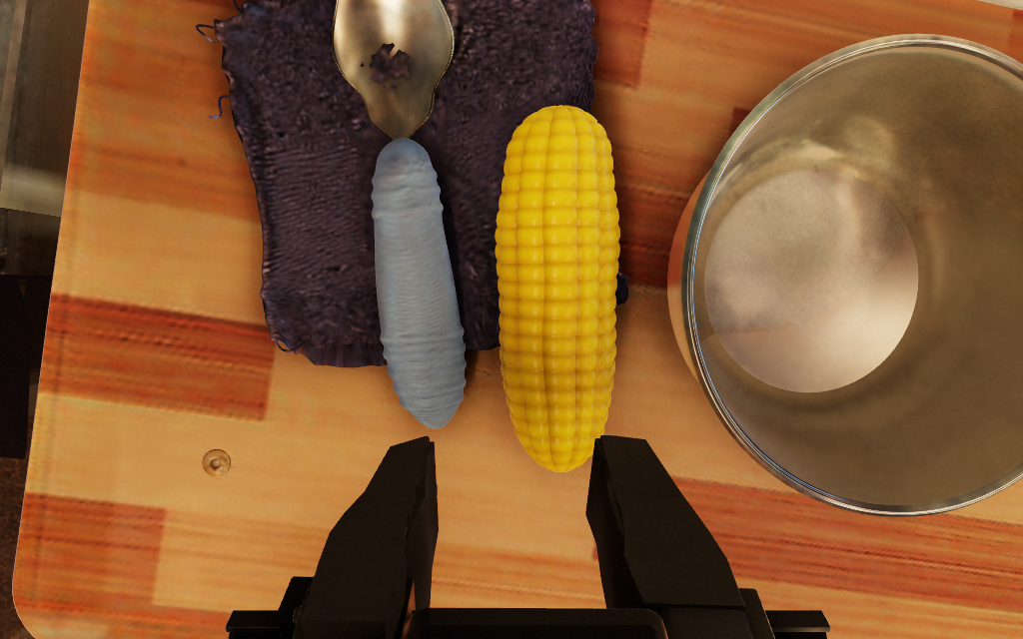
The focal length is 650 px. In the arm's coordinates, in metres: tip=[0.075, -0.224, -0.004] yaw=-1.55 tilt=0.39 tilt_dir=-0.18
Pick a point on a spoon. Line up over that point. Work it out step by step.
Spoon: at (423, 269)
Where the gripper would land: (504, 430)
Gap right in the image ~ -0.024 m
Gap up in the image ~ 0.050 m
Image right, in the arm's axes = (cos(yaw), sin(yaw)) = (cos(-1.55), sin(-1.55)) = (0.021, -1.000)
Image up, in the arm's axes = (-sin(yaw), cos(yaw)) = (1.000, 0.021)
Move = gap right * image right + gap up * image up = -0.024 * (0.021, -1.000) + 0.050 * (1.000, 0.021) = (0.049, 0.025) m
Goal = tip + move = (0.075, -0.224) + (0.049, 0.025) = (0.124, -0.199) m
Length of the move = sqrt(0.049**2 + 0.025**2) = 0.055 m
Already lined up (within 0.02 m)? 0.055 >= 0.02, so no
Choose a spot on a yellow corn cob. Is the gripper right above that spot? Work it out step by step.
Yellow corn cob: at (562, 267)
Where the gripper would land: (504, 430)
Gap right in the image ~ 0.011 m
Gap up in the image ~ 0.050 m
Image right, in the arm's axes = (cos(yaw), sin(yaw)) = (cos(-1.55), sin(-1.55)) = (0.021, -1.000)
Image up, in the arm's axes = (-sin(yaw), cos(yaw)) = (1.000, 0.021)
Move = gap right * image right + gap up * image up = 0.011 * (0.021, -1.000) + 0.050 * (1.000, 0.021) = (0.050, -0.010) m
Goal = tip + move = (0.075, -0.224) + (0.050, -0.010) = (0.125, -0.234) m
Length of the move = sqrt(0.050**2 + (-0.010)**2) = 0.051 m
Lined up (within 0.02 m)? 0.051 >= 0.02, so no
